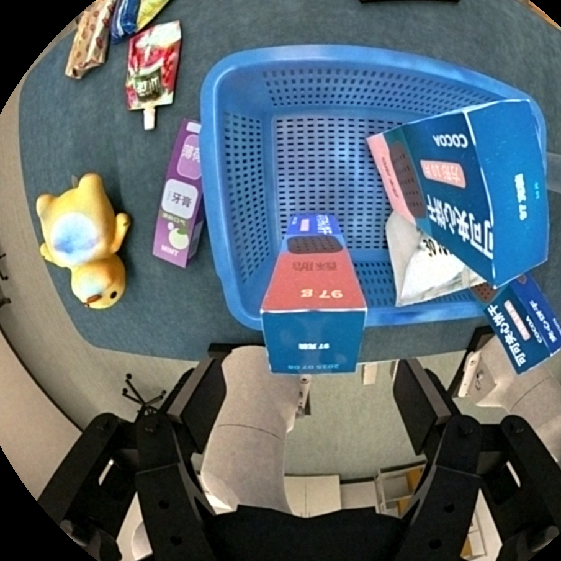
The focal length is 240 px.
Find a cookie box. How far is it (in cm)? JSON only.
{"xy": [301, 287], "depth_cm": 13.8}
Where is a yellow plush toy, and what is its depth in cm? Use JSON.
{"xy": [74, 220], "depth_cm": 19.8}
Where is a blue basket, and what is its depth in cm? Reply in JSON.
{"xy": [243, 89], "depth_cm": 16.8}
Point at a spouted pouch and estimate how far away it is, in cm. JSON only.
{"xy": [154, 80], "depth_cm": 18.6}
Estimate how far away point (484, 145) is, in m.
0.076
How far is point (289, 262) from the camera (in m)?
0.167
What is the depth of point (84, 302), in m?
0.248
